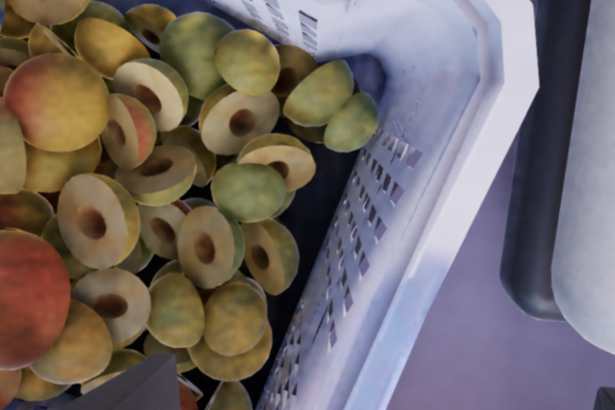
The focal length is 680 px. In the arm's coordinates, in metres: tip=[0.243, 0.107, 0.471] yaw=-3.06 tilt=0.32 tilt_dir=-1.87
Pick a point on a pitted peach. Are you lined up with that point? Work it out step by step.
Pitted peach: pixel (104, 241)
Spot straight below the gripper: (336, 157)
Gap right in the image ~ -0.130 m
Gap up in the image ~ -0.043 m
Image right, in the arm's axes = (cos(yaw), sin(yaw)) = (cos(-3.06), sin(-3.06)) = (-0.997, -0.082)
Image up, in the arm's axes = (-sin(yaw), cos(yaw)) = (0.082, -0.997)
Move = gap right * image right + gap up * image up = -0.130 * (-0.997, -0.082) + (-0.043) * (0.082, -0.997) = (0.126, 0.054) m
Goal = tip + move = (0.243, 0.107) + (0.126, 0.054) = (0.369, 0.161) m
Length of the move = sqrt(0.126**2 + 0.054**2) = 0.137 m
Lined up (within 0.02 m)? 0.137 >= 0.02, so no
